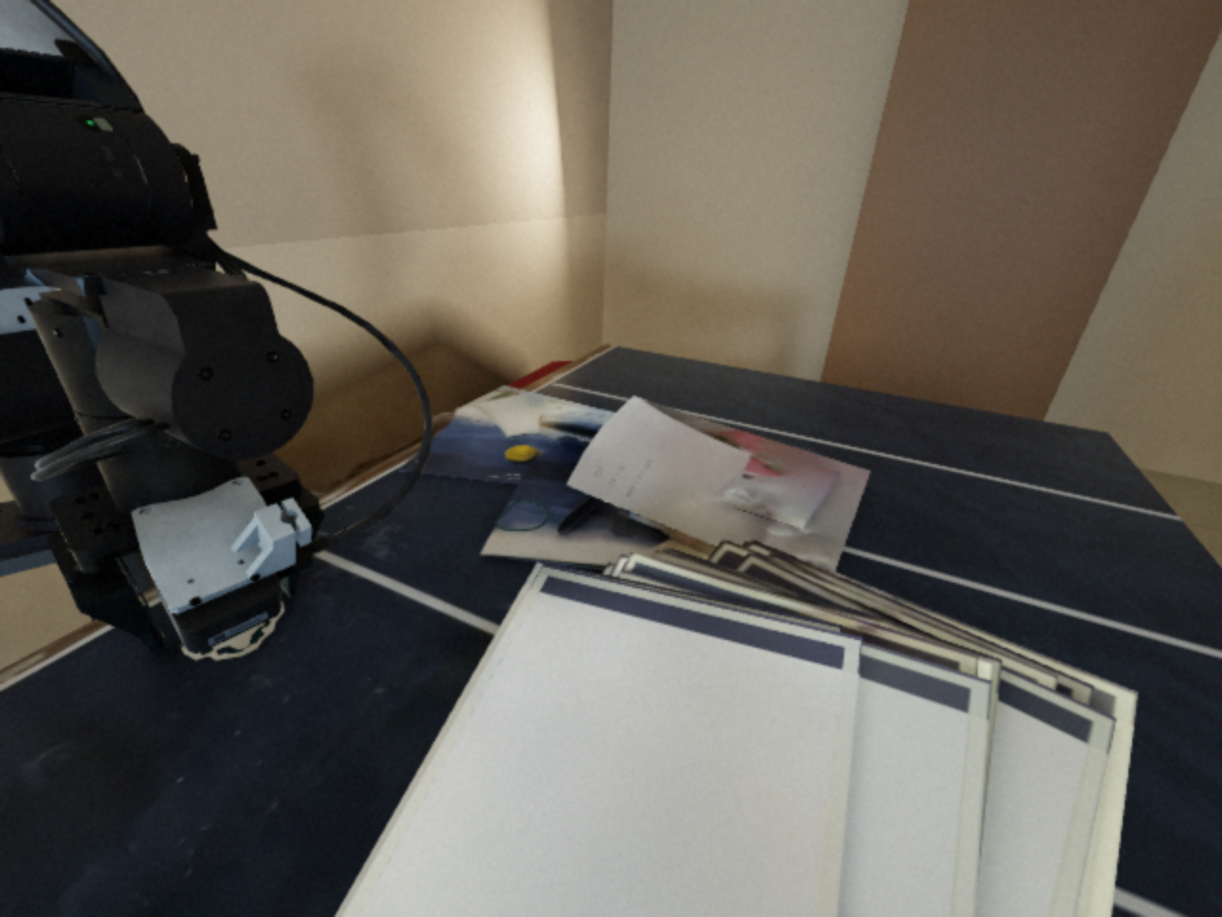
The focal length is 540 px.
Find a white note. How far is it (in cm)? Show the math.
Location: (663, 476)
Edges: (590, 444), (851, 527)
Size in pixels = sqrt((851 - 590)^2 + (527 - 444)^2) = 274 px
Actual size ≈ 22.8 cm
Depth = focal length * actual size / size in pixels = 540 * 22.8 / 274 = 44.9 cm
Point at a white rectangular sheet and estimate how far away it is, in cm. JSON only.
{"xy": [831, 851], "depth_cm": 16.4}
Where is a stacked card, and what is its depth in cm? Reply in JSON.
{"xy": [930, 868], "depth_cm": 15.9}
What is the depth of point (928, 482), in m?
0.56
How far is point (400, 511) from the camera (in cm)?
47.4
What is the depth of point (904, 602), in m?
0.25
